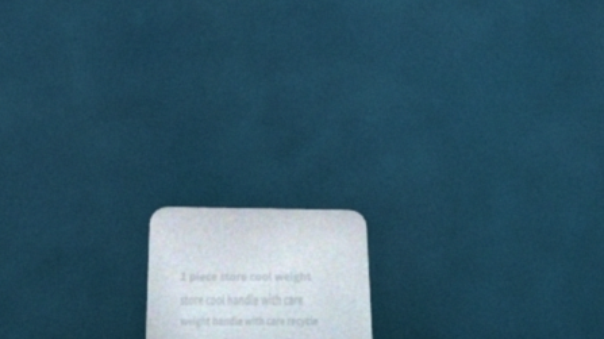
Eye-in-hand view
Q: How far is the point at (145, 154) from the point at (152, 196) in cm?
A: around 1.2 cm
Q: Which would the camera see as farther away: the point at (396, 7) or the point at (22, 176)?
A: the point at (396, 7)
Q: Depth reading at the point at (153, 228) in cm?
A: around 15.8 cm
